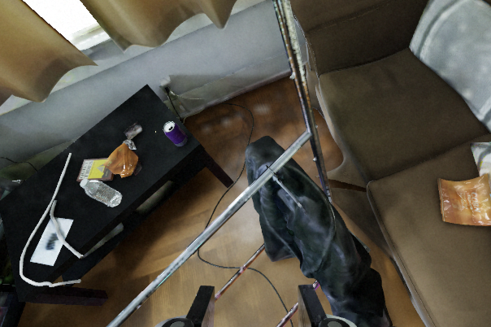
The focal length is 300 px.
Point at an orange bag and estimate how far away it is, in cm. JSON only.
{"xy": [465, 205], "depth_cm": 89.0}
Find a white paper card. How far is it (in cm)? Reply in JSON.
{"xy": [54, 246], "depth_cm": 123.8}
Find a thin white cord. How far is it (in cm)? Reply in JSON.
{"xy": [57, 189], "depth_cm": 138.7}
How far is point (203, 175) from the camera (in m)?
1.76
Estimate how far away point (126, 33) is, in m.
1.33
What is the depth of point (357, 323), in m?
1.13
